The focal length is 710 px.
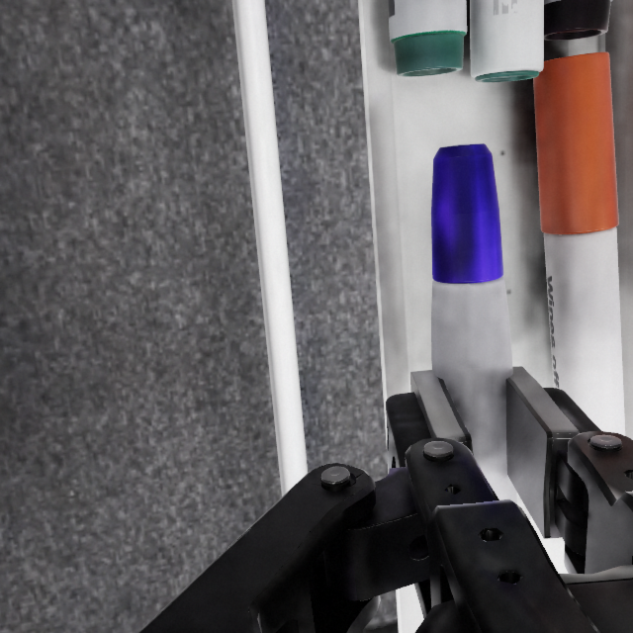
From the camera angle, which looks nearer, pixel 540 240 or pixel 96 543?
pixel 540 240

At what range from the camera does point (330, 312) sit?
99.3cm

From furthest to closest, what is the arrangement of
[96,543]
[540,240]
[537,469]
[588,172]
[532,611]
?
[96,543] > [540,240] > [588,172] > [537,469] > [532,611]

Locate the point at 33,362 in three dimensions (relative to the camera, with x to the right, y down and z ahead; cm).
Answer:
(-36.2, 5.9, 91.1)

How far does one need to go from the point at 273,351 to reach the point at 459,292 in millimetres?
673

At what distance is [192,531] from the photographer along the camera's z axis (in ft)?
3.296

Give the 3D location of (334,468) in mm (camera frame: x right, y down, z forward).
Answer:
(3, 25, 117)

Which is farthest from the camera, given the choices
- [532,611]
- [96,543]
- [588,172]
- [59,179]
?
[96,543]

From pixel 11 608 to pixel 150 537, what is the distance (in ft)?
0.669

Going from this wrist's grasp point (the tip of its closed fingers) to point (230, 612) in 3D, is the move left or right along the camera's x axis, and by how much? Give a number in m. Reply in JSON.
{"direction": "left", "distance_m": 0.047}

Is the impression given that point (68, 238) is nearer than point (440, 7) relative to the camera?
No

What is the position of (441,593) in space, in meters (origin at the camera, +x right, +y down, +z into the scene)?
(0.017, 0.039, 0.100)

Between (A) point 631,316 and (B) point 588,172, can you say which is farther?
(A) point 631,316

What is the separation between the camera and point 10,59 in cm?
84.1

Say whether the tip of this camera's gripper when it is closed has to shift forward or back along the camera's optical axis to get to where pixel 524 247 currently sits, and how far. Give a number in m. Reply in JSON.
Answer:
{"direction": "forward", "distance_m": 0.021}

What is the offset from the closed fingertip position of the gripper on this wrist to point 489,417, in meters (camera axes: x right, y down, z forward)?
(0.001, 0.002, -0.014)

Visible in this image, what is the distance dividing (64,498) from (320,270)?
0.461 metres

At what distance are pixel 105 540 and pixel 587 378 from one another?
3.018 ft

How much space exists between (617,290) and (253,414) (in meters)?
0.843

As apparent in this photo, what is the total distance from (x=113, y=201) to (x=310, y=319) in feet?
0.993

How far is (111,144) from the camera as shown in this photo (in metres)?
0.885

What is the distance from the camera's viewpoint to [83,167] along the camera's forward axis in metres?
0.882

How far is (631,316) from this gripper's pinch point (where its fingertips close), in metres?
0.058

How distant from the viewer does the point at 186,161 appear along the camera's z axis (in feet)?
2.986

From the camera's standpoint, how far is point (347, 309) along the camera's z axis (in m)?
0.998

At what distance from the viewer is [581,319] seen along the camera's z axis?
0.586ft

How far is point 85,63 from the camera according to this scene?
86.1cm
